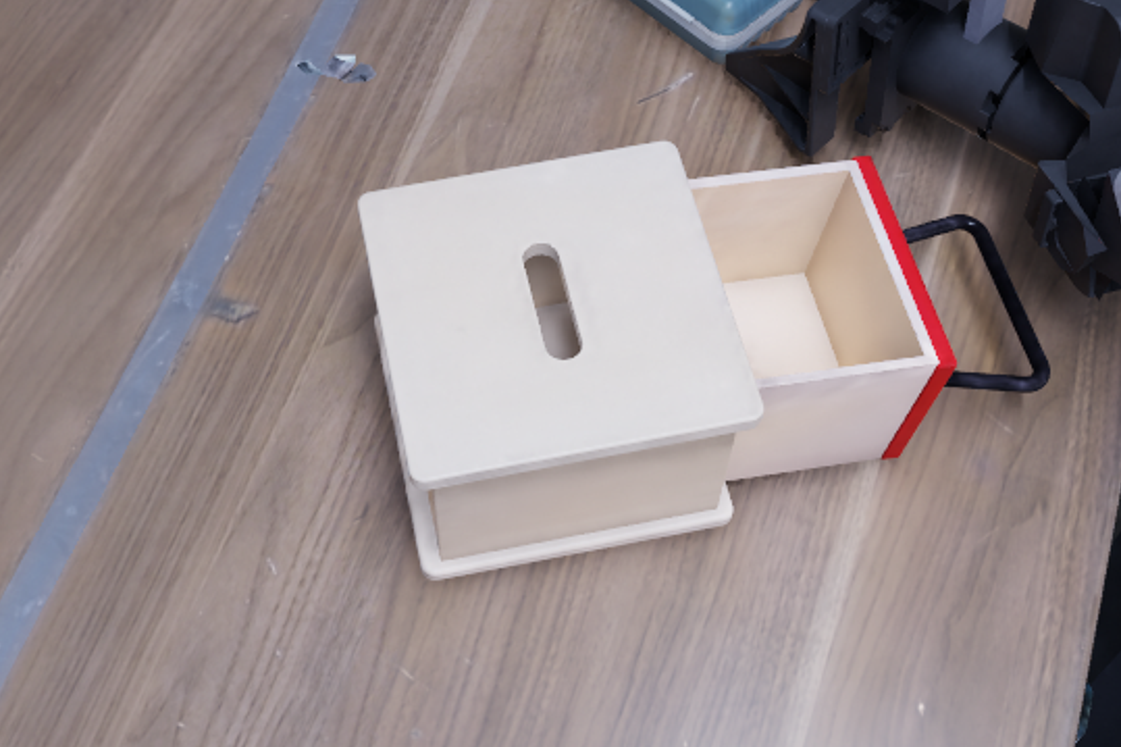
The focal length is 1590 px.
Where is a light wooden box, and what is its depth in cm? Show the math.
Pixel: (554, 284)
Opposite edges: (530, 164), (603, 547)
Size in pixels = sqrt((603 - 530)^2 + (547 - 164)^2) = 390 px
Real size ≈ 18.1 cm
Depth = focal length * real size / size in pixels = 1590 * 18.1 / 390 = 73.8 cm
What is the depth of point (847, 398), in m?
0.703
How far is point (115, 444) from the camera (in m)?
0.788
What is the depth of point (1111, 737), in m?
1.427
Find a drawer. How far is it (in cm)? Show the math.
Pixel: (774, 246)
Opposite edges: (850, 158), (891, 457)
Size in pixels = sqrt((891 - 850)^2 + (457 - 158)^2) = 302 px
Real size ≈ 14.3 cm
Depth = focal length * real size / size in pixels = 1590 * 14.3 / 302 = 75.3 cm
